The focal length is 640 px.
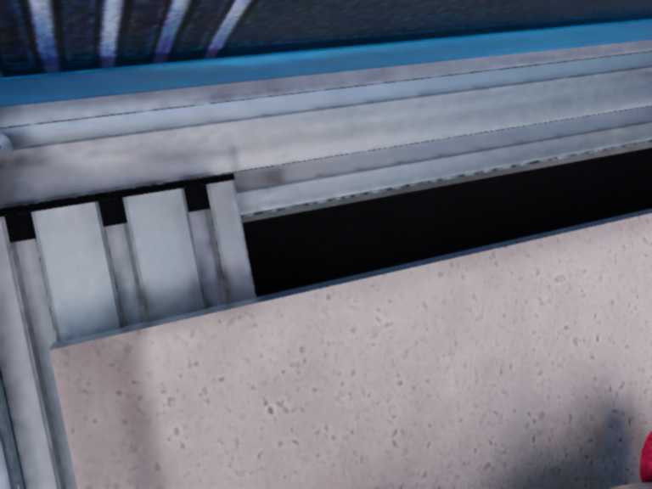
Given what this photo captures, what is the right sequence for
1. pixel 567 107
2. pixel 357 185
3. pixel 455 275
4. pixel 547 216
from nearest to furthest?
1. pixel 455 275
2. pixel 357 185
3. pixel 567 107
4. pixel 547 216

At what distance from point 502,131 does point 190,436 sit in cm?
21.1

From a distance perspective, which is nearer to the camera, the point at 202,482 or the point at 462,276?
the point at 202,482

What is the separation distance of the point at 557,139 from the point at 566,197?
0.145ft

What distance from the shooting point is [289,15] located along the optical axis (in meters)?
0.211

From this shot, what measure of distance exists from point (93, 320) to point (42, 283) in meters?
0.023

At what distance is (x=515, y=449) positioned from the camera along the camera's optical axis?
0.261m

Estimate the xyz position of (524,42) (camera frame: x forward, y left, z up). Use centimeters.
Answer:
(29.9, -9.2, 9.4)

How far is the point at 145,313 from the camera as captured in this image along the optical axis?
230mm

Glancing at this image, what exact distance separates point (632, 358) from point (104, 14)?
9.83 inches

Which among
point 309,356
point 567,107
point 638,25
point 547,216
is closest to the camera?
point 309,356

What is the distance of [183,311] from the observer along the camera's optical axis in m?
0.233

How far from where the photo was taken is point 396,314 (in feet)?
0.800

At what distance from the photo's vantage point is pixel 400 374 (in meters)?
0.244

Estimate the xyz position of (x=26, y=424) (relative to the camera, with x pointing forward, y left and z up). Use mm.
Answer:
(214, 100, -60)

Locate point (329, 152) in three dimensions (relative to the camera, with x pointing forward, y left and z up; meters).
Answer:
(0.287, -0.002, 0.041)

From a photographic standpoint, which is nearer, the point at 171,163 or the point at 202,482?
the point at 202,482

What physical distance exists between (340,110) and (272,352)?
0.119 meters

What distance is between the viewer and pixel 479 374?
0.839 feet

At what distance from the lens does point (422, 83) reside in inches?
12.13

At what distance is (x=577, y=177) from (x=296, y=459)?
0.770ft

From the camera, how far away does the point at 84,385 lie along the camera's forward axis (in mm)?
205

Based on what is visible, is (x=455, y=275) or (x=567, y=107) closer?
(x=455, y=275)
